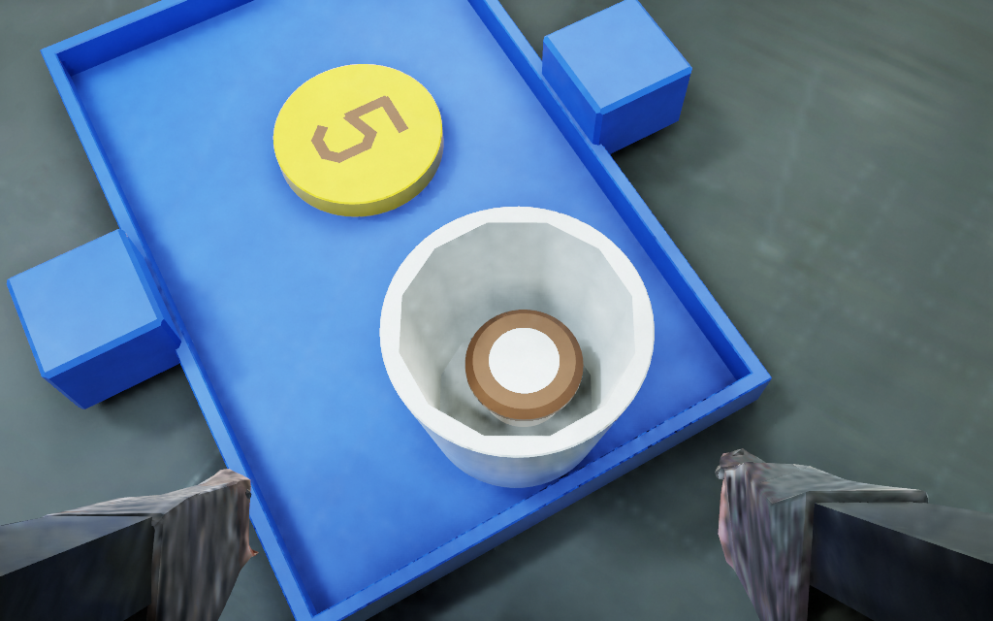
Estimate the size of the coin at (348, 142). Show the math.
Real span ~ 3.8 cm
Edges: (276, 157), (442, 123)
Span in pixels = sqrt((442 - 276)**2 + (157 - 123)**2) = 169 px
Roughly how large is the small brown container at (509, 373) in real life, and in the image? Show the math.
Real span ~ 2.2 cm
Edges: (483, 324), (565, 406)
Span in pixels = sqrt((565 - 483)**2 + (406 - 324)**2) = 116 px
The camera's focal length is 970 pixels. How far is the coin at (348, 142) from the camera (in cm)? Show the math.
Depth = focal length * real span / span in pixels = 970 * 3.8 / 169 = 21.8 cm
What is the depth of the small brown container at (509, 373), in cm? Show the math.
Depth = focal length * real span / span in pixels = 970 * 2.2 / 116 = 18.4 cm
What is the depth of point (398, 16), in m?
0.240
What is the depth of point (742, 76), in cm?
23.5
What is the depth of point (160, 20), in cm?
23.3
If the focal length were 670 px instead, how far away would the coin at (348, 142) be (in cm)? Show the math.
Depth = focal length * real span / span in pixels = 670 * 3.8 / 169 = 15.1 cm
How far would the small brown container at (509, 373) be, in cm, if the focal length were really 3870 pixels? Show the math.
Depth = focal length * real span / span in pixels = 3870 * 2.2 / 116 = 73.4 cm
